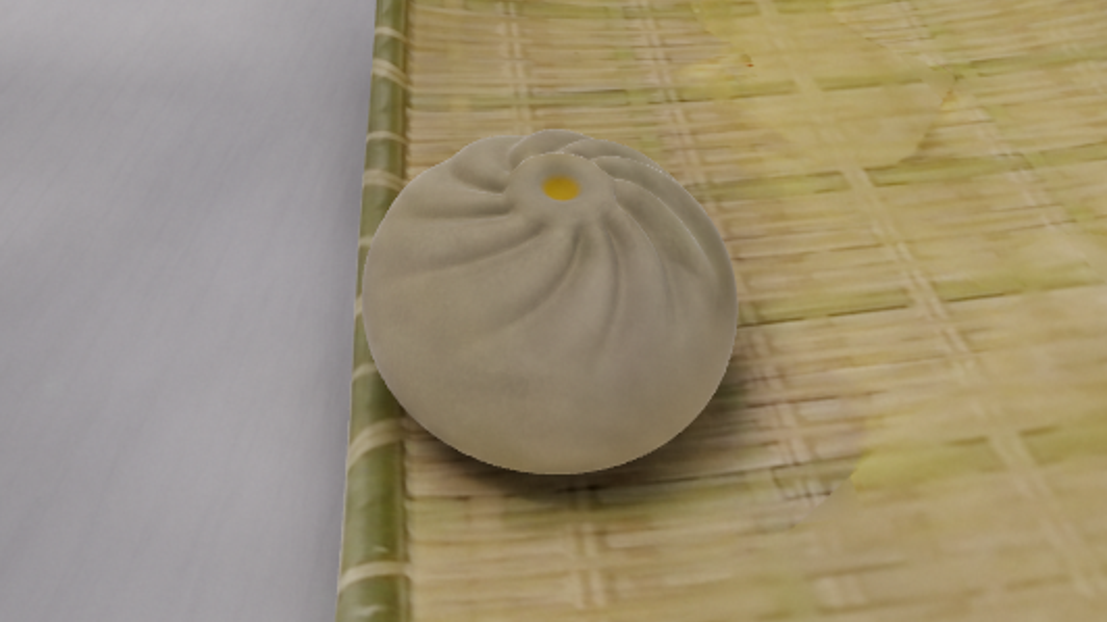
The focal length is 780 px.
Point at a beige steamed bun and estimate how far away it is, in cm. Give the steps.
Pixel: (550, 267)
Opposite edges: (362, 301), (738, 301)
Span in the image = 738 - 362 = 376 px
Actual span ≈ 5.4 cm
Distance from the camera = focal length × actual span / span in the image = 780 × 5.4 / 376 = 11.2 cm
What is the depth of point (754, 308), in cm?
14.5
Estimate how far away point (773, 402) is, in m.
0.131
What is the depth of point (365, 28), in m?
0.222
